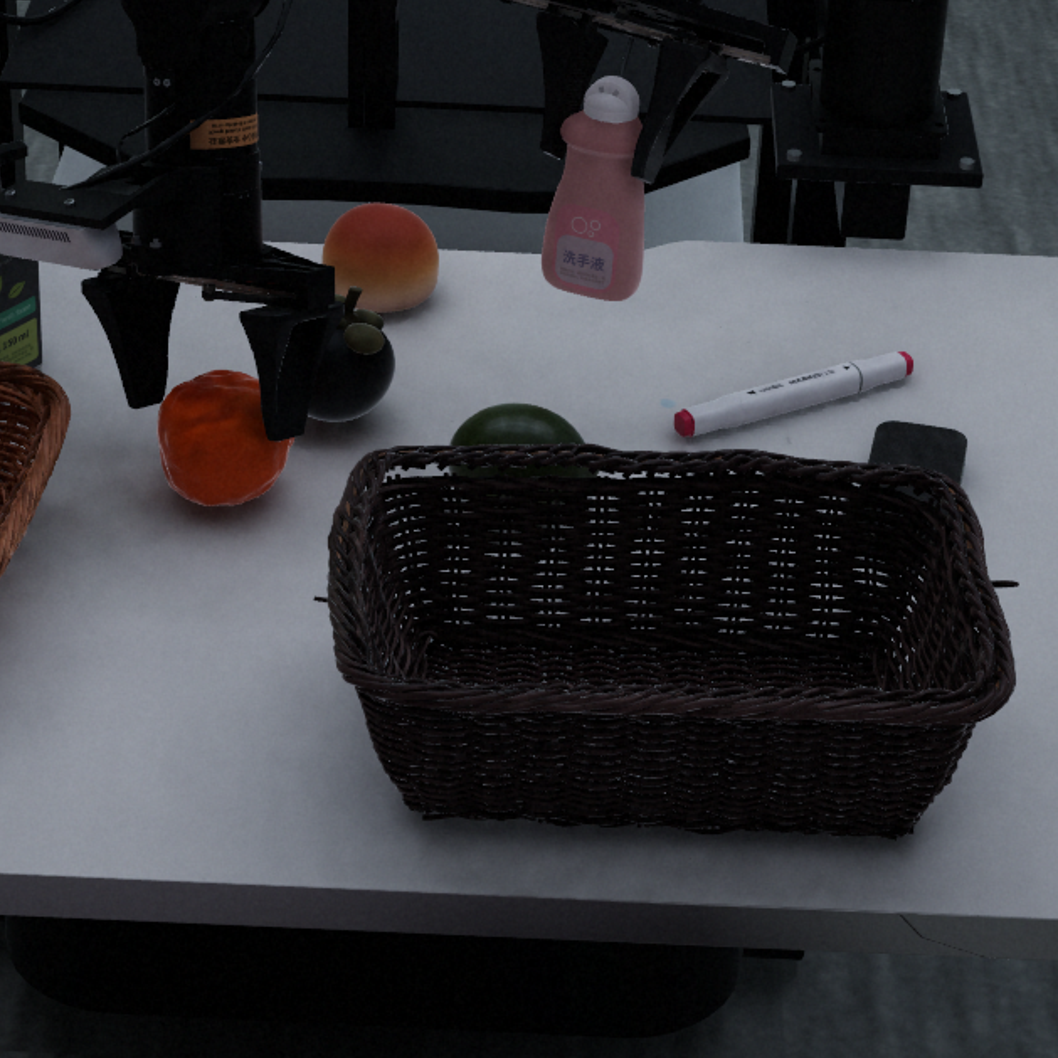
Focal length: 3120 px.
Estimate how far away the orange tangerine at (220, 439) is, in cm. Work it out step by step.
True size: about 6.9 cm
Opposite edges: (190, 380), (250, 499)
Size in the image = sqrt((250 - 190)^2 + (499 - 380)^2) = 133 px
Depth = focal length * true size / size in the image = 3120 * 6.9 / 133 = 161.9 cm
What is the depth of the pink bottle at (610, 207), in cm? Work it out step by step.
True size: about 4.8 cm
Opposite edges: (553, 199), (643, 212)
Size in the image = sqrt((643 - 553)^2 + (212 - 199)^2) = 91 px
Depth = focal length * true size / size in the image = 3120 * 4.8 / 91 = 164.6 cm
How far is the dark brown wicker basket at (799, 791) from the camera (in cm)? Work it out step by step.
True size: about 30.0 cm
Opposite edges: (333, 628), (1012, 651)
Size in the image = sqrt((1012 - 333)^2 + (651 - 628)^2) = 679 px
Depth = focal length * true size / size in the image = 3120 * 30.0 / 679 = 137.8 cm
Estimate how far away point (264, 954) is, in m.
2.270
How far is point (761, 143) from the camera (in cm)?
270.5
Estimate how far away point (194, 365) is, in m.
1.750
